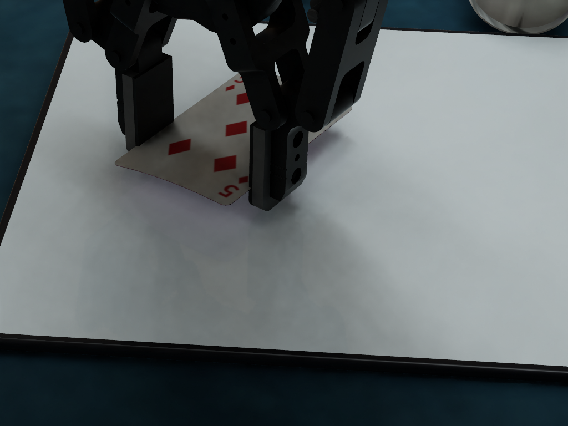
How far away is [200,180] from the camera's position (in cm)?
50.3

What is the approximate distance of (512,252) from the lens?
49.6 cm

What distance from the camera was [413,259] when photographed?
19.35 inches

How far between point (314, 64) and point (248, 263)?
0.261 ft

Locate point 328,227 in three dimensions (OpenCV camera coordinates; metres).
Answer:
(0.017, 0.005, 0.505)

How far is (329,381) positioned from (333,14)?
0.120m

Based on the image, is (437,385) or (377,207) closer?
(437,385)

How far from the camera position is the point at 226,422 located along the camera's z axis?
1.411ft

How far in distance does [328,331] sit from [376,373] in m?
0.022

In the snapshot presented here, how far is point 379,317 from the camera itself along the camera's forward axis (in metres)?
0.465

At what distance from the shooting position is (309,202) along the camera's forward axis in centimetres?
51.8

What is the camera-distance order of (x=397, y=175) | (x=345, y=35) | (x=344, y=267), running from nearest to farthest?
(x=345, y=35) < (x=344, y=267) < (x=397, y=175)

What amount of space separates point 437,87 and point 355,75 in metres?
0.125

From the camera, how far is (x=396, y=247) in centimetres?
49.7

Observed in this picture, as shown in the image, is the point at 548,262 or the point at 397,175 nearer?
the point at 548,262

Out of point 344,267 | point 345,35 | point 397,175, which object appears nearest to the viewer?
point 345,35

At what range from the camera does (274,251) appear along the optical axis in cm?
49.3

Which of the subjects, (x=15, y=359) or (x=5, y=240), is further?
(x=5, y=240)

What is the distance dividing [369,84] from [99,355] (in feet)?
0.647

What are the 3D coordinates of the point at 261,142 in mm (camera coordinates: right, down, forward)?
(-8, -25, 487)

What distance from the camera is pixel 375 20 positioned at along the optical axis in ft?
1.484

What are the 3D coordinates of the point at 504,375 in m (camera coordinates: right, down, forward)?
(0.073, 0.054, 0.447)
